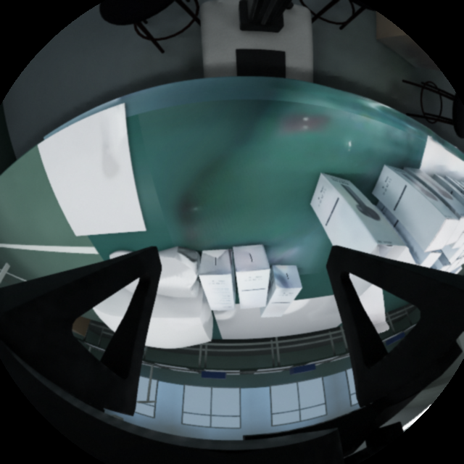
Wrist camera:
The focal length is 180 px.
Hey, how wide's the box at column 258, row 270? Tell me briefly.
I'd say 6.9 centimeters.

what is distance of the white box at column 395, row 193 to the camera
Tell me briefly.
The depth is 23.6 centimeters.

